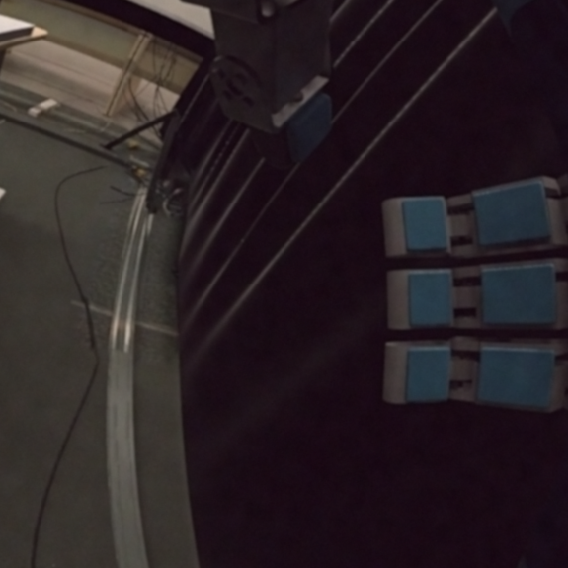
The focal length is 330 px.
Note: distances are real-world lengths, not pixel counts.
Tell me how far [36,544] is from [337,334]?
77.4cm

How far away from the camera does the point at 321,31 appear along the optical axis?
0.230 feet

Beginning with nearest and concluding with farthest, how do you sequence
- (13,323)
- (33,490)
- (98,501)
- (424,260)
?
(424,260)
(33,490)
(98,501)
(13,323)

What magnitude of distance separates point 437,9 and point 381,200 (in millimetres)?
415

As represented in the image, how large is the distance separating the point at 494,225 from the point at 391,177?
359mm

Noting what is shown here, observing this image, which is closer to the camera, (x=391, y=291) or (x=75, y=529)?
(x=391, y=291)

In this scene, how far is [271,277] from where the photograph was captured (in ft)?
1.978

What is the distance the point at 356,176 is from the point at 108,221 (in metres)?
1.078

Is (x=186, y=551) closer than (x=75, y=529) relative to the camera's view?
No

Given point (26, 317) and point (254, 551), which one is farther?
point (26, 317)

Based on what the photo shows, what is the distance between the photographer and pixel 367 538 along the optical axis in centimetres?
29.0

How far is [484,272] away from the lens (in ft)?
0.373

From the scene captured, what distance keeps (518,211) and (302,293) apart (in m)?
0.458

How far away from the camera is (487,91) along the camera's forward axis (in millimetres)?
329

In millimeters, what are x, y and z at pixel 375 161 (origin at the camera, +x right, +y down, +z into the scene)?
(138, -184, 452)

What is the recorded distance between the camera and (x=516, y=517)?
17.5cm

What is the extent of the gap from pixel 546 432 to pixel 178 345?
1.006 m

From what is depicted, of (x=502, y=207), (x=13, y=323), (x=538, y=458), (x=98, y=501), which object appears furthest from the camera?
(x=13, y=323)

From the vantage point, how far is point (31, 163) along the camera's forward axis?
1.061 metres

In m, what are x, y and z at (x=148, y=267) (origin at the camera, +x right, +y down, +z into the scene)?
(-0.512, -0.062, 1.161)

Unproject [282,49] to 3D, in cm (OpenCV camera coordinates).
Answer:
(-0.1, -5.5, 6.3)

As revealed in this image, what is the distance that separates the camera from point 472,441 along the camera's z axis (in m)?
0.269

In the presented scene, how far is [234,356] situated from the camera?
676mm
